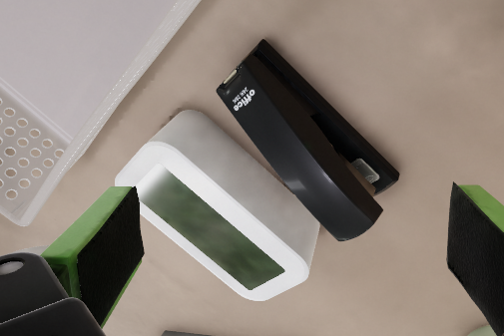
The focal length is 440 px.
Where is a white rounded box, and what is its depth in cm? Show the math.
Position in the image: (207, 182)
Opposite edges: (147, 141), (302, 282)
Apparent size = sqrt((302 - 147)**2 + (282 - 141)**2) = 210 px
Real size ~ 13.6 cm
Distance = focal length * real size / apparent size = 440 * 13.6 / 210 = 28.5 cm
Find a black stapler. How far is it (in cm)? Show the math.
Position in the image: (302, 150)
Opposite edges: (232, 70), (378, 217)
Apparent size = sqrt((378 - 232)**2 + (217 - 70)**2) = 207 px
Real size ~ 11.2 cm
Distance = focal length * real size / apparent size = 440 * 11.2 / 207 = 23.8 cm
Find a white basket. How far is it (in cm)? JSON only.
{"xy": [92, 38], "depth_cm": 28.8}
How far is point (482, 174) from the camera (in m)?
0.259
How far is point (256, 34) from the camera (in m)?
0.252
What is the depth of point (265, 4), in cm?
24.0
